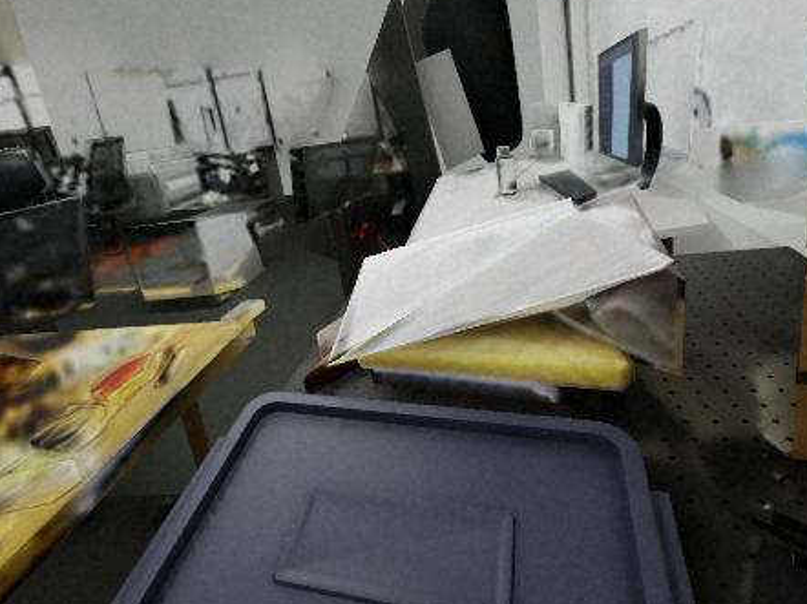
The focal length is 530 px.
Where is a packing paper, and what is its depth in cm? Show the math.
Position in the image: (402, 312)
Opposite edges: (358, 277), (684, 286)
Span in pixels = sqrt((684 - 358)^2 + (286 - 277)^2) = 326 px
Physical span ≈ 33.8 cm
Depth = focal length * physical span / span in pixels = 530 * 33.8 / 326 = 55.0 cm
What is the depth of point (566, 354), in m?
0.497
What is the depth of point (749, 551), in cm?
36.9
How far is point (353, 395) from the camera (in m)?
0.641
